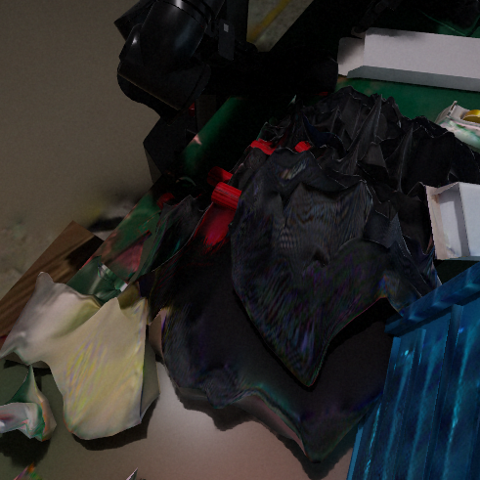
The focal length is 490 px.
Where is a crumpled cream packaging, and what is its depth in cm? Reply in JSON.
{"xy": [73, 330], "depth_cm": 89.3}
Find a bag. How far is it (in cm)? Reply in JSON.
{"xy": [294, 236], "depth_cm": 75.8}
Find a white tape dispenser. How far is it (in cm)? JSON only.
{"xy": [473, 133], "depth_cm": 106.1}
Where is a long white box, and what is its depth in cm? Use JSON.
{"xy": [364, 59], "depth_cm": 114.4}
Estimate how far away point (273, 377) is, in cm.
76.6
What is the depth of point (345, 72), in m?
1.178
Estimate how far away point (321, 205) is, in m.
0.755
